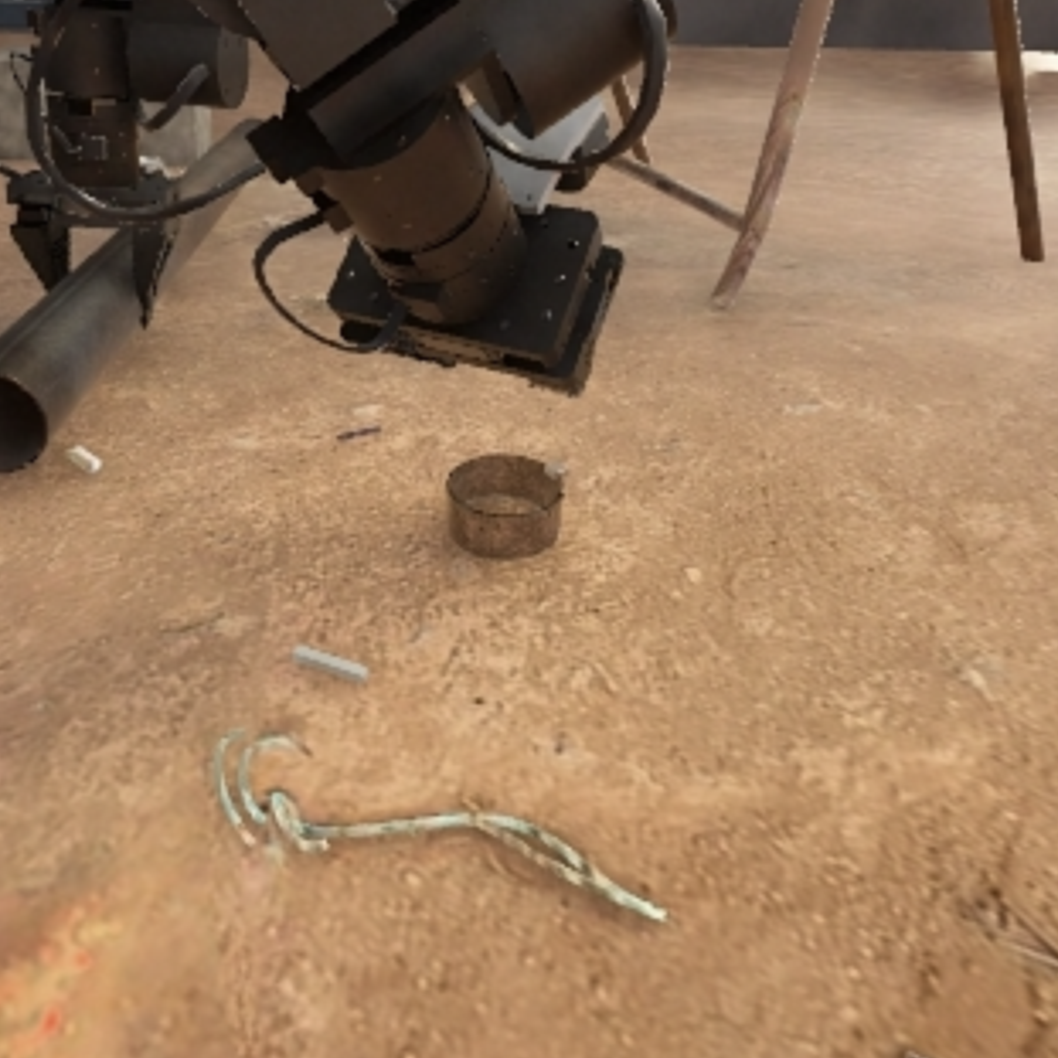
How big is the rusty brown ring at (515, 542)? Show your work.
True span ~ 5.7 cm
Edges: (446, 501), (560, 514)
Span in pixels = sqrt((560 - 446)**2 + (514 - 501)**2) = 115 px
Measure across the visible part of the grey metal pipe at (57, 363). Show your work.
True span ~ 5.7 cm
Edges: (19, 320), (85, 394)
Span in pixels = sqrt((85 - 19)**2 + (394 - 320)**2) = 99 px
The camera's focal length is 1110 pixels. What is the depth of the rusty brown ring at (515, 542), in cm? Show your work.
Distance = focal length * true span / span in pixels = 1110 * 5.7 / 115 = 55.0 cm
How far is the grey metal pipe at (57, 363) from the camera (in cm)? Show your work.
Distance = focal length * true span / span in pixels = 1110 * 5.7 / 99 = 63.9 cm
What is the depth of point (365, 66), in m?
0.345
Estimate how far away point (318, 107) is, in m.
0.346
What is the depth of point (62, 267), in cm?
77.1
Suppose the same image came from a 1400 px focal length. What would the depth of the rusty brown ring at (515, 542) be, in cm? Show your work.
Distance = focal length * true span / span in pixels = 1400 * 5.7 / 115 = 69.4 cm
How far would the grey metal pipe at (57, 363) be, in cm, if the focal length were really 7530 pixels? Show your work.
Distance = focal length * true span / span in pixels = 7530 * 5.7 / 99 = 433.5 cm
